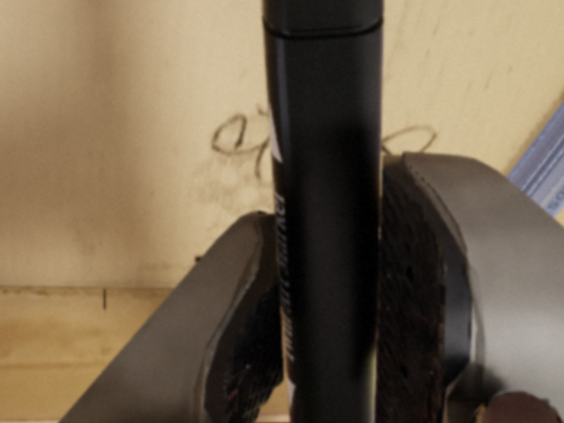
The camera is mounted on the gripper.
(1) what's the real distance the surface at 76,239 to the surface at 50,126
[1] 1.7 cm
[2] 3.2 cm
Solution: 2
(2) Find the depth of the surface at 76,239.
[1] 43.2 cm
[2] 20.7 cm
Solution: 2
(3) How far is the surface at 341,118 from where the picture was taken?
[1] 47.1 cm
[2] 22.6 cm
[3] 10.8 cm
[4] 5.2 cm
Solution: 3
